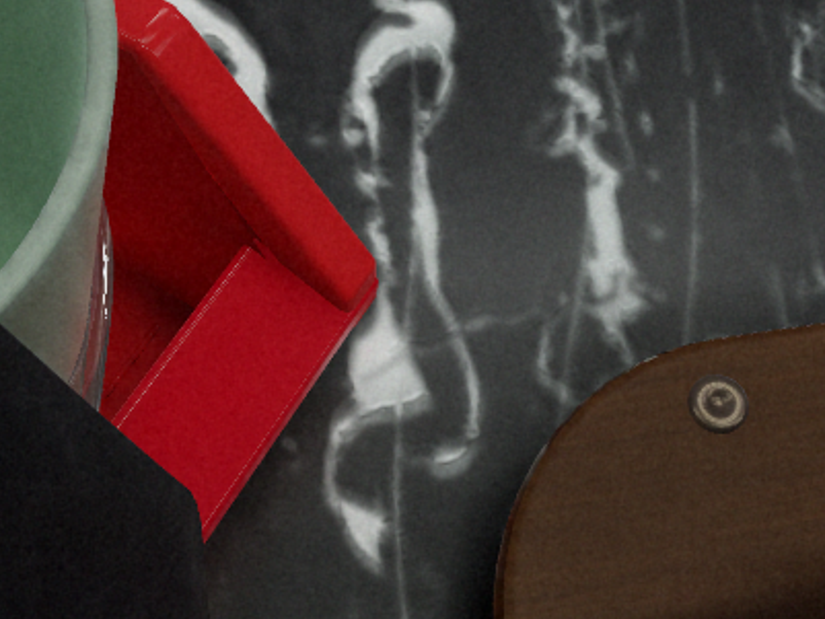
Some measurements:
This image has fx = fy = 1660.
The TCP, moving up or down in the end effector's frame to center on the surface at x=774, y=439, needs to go 88 millimetres down.
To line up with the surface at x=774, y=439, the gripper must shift right.
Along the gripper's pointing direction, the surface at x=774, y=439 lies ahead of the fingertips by 170 millimetres.
